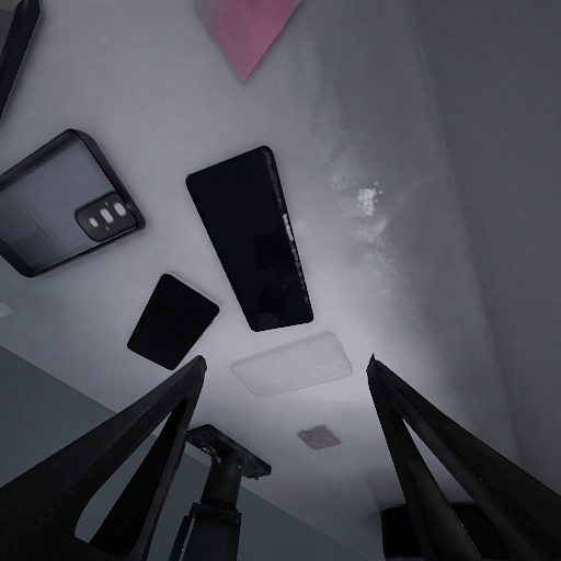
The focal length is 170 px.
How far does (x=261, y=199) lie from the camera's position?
13.3 centimetres

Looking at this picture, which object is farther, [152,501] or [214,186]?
[214,186]

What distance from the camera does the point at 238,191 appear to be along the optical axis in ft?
0.43

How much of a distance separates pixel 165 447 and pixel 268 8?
9.25 inches

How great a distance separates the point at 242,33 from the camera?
0.10m

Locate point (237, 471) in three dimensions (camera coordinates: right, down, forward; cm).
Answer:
(-8.0, 35.2, 30.6)

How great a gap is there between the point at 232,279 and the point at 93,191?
0.14 metres

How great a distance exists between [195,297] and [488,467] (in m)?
0.20

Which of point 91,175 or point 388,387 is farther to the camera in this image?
point 91,175

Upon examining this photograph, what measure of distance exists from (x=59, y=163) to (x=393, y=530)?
2.748ft

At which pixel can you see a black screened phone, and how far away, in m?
(190,310), 0.187 m

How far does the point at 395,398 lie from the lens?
7.1 cm

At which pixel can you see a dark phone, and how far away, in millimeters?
[245, 205], 136 millimeters

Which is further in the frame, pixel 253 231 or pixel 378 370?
pixel 253 231

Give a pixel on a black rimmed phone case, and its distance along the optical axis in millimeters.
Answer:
(39, 237), 169 millimeters

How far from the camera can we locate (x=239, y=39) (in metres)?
0.10

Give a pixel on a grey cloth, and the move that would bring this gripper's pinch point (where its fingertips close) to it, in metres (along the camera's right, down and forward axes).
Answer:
(323, 439), offset (0.073, 0.232, 0.197)

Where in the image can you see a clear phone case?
[323, 356]

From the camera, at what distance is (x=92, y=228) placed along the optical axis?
0.528 feet

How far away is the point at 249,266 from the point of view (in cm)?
15.8

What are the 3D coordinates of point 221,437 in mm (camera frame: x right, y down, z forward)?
(-109, 293, 310)

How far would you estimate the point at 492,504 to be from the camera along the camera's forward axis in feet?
0.13
